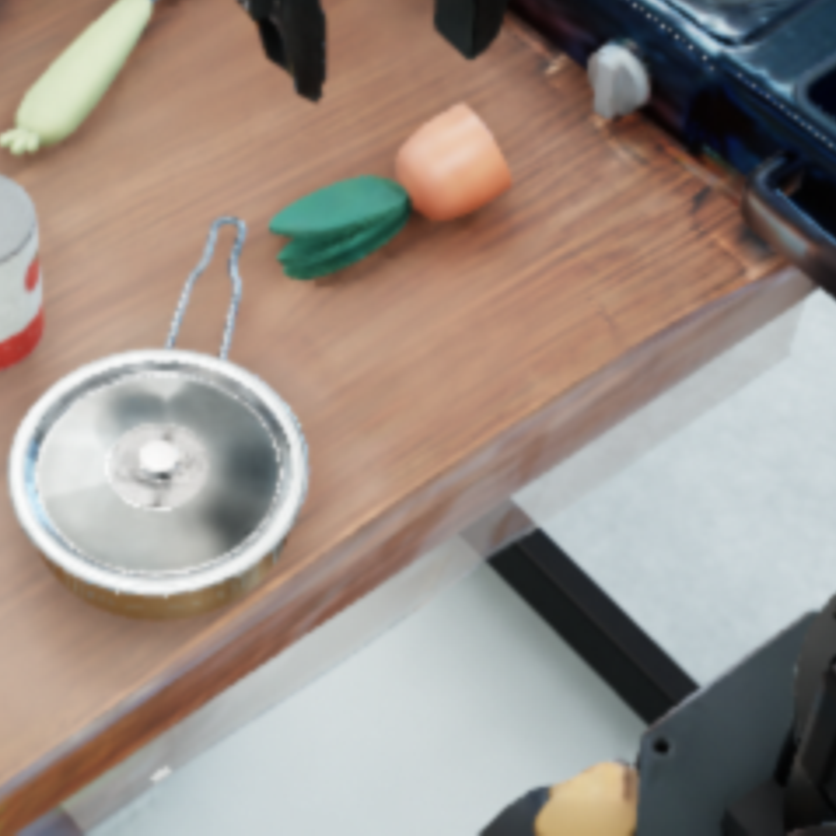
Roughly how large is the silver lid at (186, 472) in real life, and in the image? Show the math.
Physical size ≈ 9.8 cm
Edges: (7, 472), (307, 472)
Apparent size = 307 - 7 = 300 px
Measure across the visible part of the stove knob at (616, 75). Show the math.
Physical size ≈ 2.9 cm
Edges: (610, 45), (625, 114)
Apparent size = √((625 - 610)² + (114 - 45)²) = 71 px
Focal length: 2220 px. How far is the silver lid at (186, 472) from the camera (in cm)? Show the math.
Depth = focal length · physical size / apparent size = 2220 · 9.8 / 300 = 72.5 cm
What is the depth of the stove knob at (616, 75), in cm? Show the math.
Depth = focal length · physical size / apparent size = 2220 · 2.9 / 71 = 90.7 cm
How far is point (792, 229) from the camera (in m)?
0.816
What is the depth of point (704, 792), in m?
0.661
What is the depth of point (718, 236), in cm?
85.6
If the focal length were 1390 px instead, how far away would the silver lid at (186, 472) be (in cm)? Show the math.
Depth = focal length · physical size / apparent size = 1390 · 9.8 / 300 = 45.4 cm
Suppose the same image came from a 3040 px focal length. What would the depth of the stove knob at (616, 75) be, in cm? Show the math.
Depth = focal length · physical size / apparent size = 3040 · 2.9 / 71 = 124.2 cm
